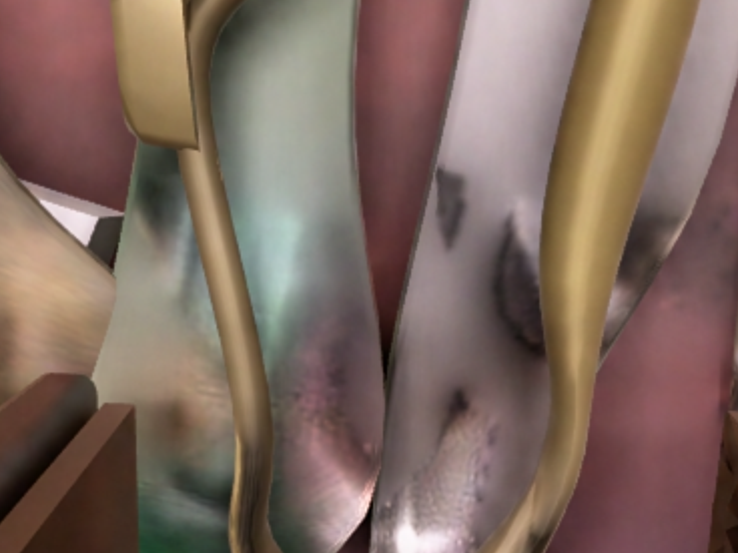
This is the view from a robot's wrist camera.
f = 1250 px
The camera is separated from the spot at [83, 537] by 0.07 m.
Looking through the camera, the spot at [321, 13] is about 0.10 m away.
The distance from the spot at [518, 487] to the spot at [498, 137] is 0.03 m.
